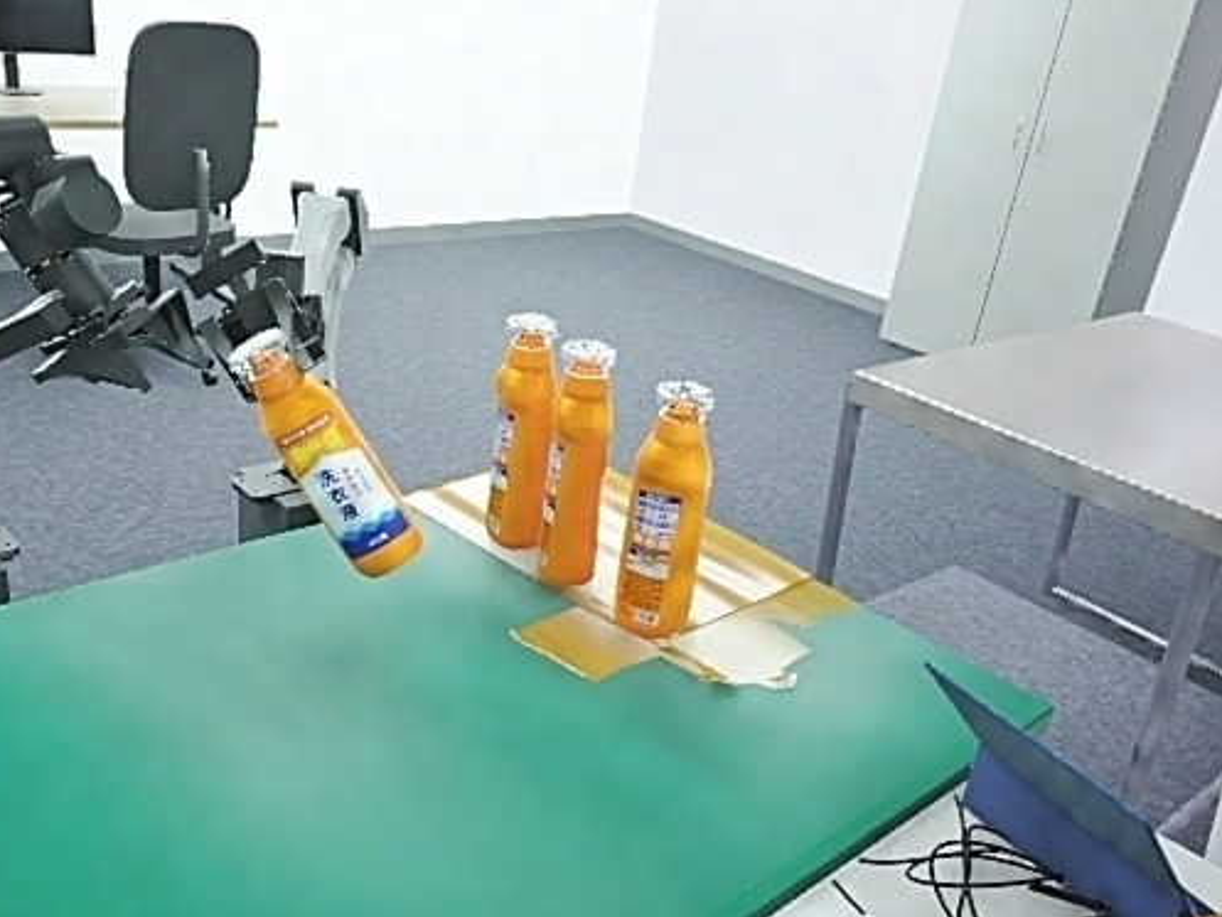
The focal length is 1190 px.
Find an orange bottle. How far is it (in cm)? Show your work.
Pixel: (355, 483)
Endpoints: (274, 373), (399, 567)
Apparent size = sqrt((399 - 274)^2 + (567 - 373)^2) = 231 px
True size ≈ 25.8 cm
Distance = focal length * true size / apparent size = 1190 * 25.8 / 231 = 132.9 cm
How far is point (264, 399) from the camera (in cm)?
124.1
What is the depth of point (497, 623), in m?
1.38
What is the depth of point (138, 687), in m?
1.19
